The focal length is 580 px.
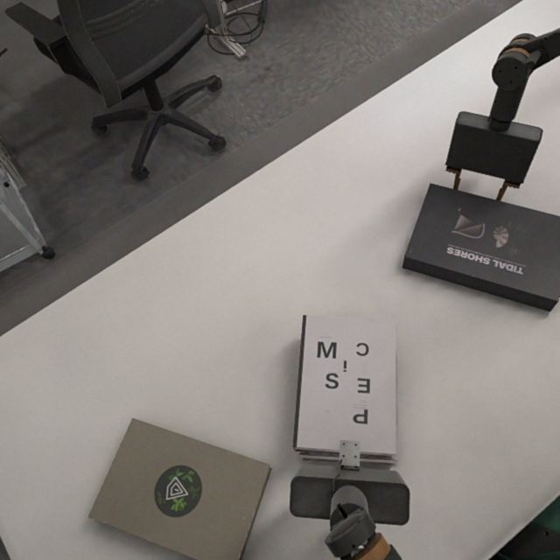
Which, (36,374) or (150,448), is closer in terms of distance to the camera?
(150,448)

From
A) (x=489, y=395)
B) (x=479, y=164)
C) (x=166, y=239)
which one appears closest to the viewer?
(x=489, y=395)

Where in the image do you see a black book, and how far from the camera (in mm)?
[493, 242], 1037 mm

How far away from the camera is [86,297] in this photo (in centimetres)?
111.3

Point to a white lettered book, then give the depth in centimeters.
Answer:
(339, 355), 92.9 centimeters

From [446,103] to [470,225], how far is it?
341 millimetres

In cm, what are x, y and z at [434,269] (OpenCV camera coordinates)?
(27.6, -1.8, 104.1)

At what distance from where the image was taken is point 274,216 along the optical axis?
116.0 centimetres

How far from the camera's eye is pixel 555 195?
112.2 cm

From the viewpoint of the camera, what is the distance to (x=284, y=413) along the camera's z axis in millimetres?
975

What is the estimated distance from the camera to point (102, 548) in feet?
2.965

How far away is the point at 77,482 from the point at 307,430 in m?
0.395

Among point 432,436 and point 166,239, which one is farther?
point 166,239

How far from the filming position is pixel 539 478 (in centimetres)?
89.2

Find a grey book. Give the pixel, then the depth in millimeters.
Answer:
(207, 508), 882 millimeters

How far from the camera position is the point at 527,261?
1.015 meters

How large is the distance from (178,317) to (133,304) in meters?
0.093

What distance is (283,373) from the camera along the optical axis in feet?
3.306

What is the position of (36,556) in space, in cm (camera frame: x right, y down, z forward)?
(-38.0, 43.0, 90.7)

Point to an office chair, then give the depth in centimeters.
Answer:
[131,50], 165.9 centimeters

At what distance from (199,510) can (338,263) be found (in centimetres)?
49.4
